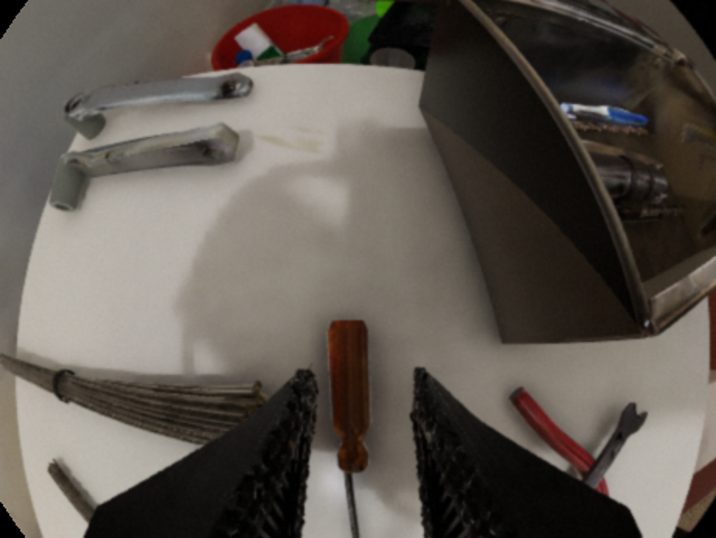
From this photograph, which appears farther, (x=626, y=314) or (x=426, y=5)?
(x=426, y=5)

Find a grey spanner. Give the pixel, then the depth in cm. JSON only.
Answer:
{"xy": [611, 450], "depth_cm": 9.8}

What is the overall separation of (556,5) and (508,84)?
9.0cm

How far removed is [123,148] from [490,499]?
22.7cm

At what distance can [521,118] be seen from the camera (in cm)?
7.6

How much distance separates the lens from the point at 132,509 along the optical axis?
2.5cm

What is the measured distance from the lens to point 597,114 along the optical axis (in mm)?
156

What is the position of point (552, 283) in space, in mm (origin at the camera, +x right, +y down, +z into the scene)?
(62, 5, 83)

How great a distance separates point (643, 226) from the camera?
14.5cm

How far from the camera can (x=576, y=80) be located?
0.14 meters

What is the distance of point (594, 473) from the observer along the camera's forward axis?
3.78 inches

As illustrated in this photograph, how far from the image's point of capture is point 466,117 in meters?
0.11

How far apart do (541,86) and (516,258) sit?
0.210ft

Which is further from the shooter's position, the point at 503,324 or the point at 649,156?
the point at 649,156

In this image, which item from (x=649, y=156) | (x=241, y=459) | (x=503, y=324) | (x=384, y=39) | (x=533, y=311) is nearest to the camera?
(x=241, y=459)

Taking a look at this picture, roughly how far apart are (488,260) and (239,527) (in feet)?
0.44

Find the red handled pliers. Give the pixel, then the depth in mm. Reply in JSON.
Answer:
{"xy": [550, 434], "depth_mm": 109}

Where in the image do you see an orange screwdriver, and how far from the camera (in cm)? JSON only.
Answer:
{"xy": [350, 336], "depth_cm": 11.8}

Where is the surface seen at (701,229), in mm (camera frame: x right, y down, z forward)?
(286, -34, 130)

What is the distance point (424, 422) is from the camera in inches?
2.91
